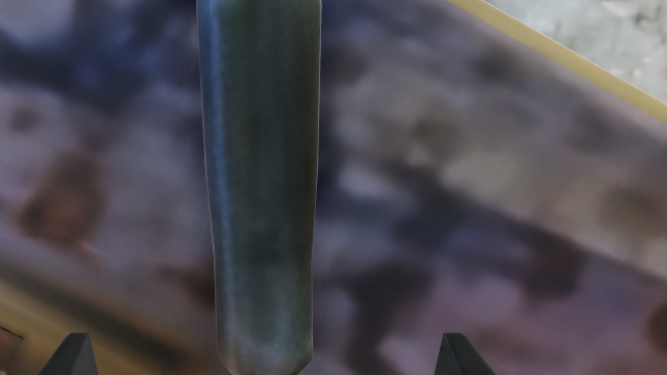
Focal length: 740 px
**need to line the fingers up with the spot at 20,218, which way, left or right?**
Left, as far as I can tell.

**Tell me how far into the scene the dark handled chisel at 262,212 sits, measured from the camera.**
Somewhere near 16.5 centimetres.

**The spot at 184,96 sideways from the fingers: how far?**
It's 2.0 centimetres left.

